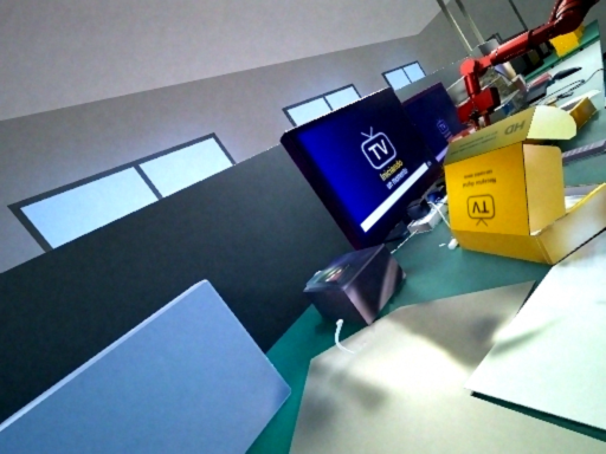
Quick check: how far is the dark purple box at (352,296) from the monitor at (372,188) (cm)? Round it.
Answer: Around 45 centimetres.
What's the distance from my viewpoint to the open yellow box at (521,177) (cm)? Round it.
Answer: Somewhere near 41 centimetres.
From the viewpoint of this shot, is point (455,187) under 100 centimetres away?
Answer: yes
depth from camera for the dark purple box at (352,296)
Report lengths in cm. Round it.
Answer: The camera is 56 centimetres from the dark purple box at (352,296).
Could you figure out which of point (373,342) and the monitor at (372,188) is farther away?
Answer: The farther one is the monitor at (372,188).
